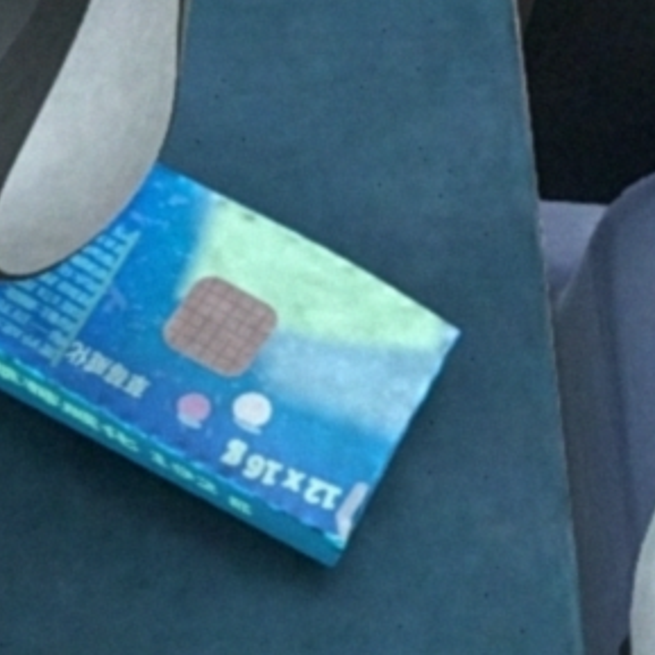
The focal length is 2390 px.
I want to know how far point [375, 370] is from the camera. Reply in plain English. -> I'd estimate 0.85 m.
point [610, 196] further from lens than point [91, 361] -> yes
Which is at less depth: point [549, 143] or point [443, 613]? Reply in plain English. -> Point [443, 613], I think.
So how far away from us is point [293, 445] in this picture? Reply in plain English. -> About 0.84 m from the camera.
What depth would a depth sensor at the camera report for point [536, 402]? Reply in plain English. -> Approximately 0.90 m.
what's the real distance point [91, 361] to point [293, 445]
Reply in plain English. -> The distance is about 0.08 m.
